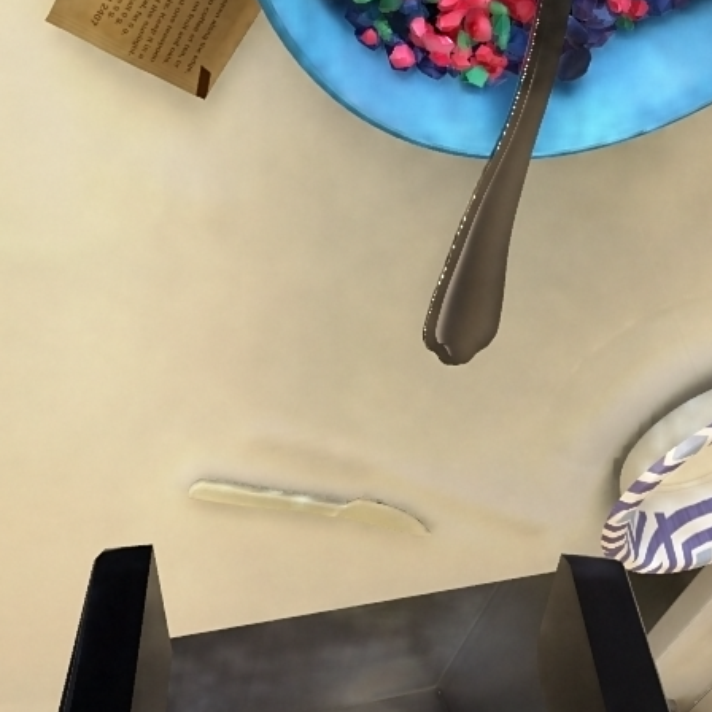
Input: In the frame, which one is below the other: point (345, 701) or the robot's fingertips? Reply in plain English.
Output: In the frame, point (345, 701) is below the robot's fingertips.
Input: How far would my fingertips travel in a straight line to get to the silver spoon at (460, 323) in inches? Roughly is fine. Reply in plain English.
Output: The gap is 6 in.
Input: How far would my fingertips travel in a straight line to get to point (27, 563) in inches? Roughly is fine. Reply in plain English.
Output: The gap is 13 in.
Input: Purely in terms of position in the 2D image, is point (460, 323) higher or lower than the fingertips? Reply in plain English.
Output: In the 2D image, point (460, 323) appears higher than the fingertips.
